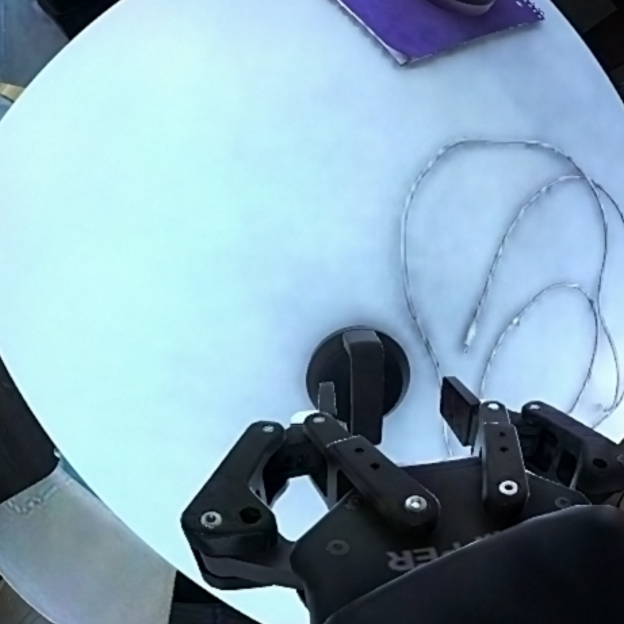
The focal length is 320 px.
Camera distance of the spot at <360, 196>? About 21.9cm
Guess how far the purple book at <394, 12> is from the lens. About 18.3cm
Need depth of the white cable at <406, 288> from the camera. About 20.3cm
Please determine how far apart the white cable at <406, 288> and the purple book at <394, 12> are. About 23.8cm
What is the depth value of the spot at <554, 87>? About 19.6cm
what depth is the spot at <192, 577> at About 28.6cm
